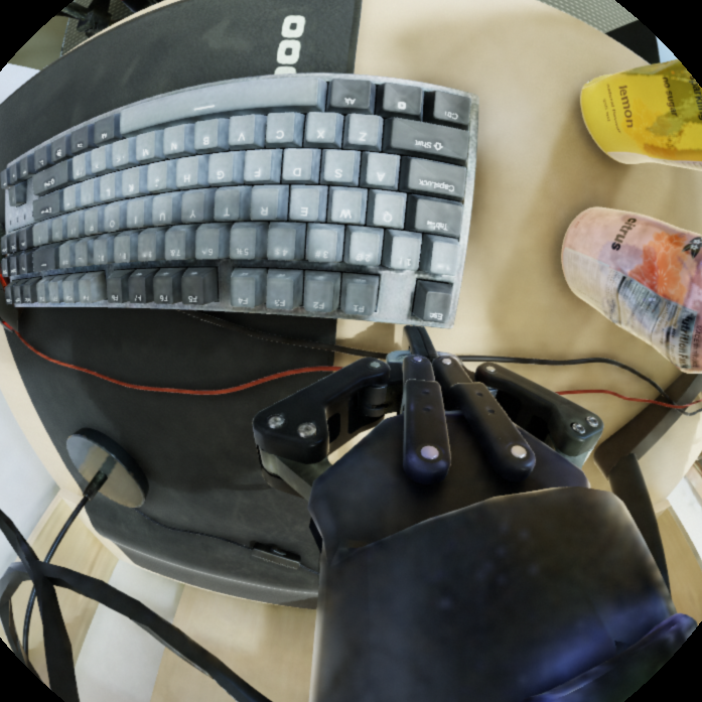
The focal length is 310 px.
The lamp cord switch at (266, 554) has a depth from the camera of 305 mm.
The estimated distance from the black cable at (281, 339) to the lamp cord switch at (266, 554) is 283 mm.
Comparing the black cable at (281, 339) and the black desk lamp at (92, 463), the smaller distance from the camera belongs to the black cable.
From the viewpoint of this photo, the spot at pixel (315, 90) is 104 mm away.
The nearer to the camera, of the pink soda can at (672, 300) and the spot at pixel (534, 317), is the pink soda can at (672, 300).
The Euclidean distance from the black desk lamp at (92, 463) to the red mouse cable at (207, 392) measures 223 mm.
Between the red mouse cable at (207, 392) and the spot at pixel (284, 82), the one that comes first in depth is the spot at pixel (284, 82).
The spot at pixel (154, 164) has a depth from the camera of 116 mm.
